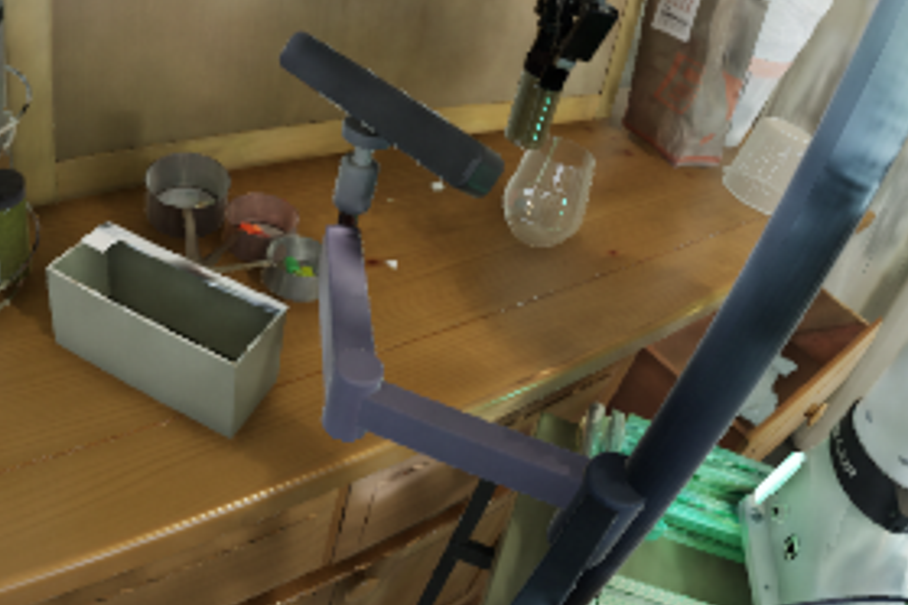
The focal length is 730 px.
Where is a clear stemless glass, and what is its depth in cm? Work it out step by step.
Position in the image: (538, 213)
Edges: (524, 243), (575, 143)
Size in pixels = √((575 − 524)² + (243 − 143)²) = 112 px
Physical size ≈ 12.5 cm
Depth = focal length × physical size ÷ size in pixels = 730 × 12.5 ÷ 112 = 81.5 cm
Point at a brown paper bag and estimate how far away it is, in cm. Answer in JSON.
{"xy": [678, 24], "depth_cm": 101.3}
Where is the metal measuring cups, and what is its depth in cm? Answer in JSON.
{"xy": [164, 177], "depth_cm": 67.9}
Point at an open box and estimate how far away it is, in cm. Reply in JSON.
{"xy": [109, 323], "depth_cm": 47.0}
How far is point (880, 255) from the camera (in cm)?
167.1
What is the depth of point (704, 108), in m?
1.03
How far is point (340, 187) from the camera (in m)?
0.47
